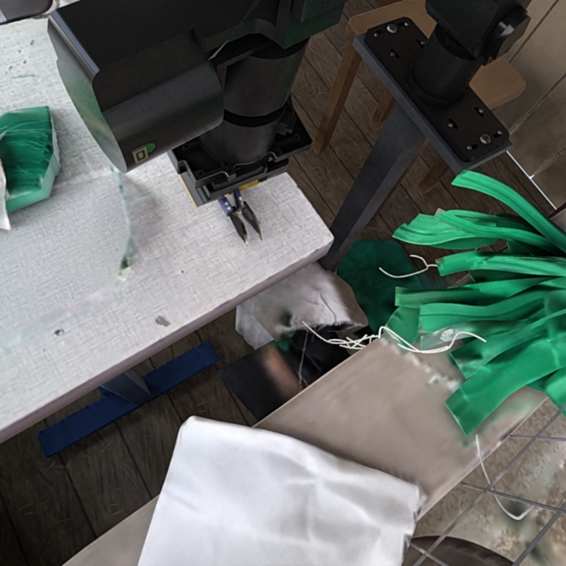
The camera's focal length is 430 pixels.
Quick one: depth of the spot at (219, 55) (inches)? approximately 7.9 inches
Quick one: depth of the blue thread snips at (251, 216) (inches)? approximately 15.5 inches
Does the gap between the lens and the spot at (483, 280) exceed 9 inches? yes
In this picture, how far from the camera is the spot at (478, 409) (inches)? approximately 12.1 inches
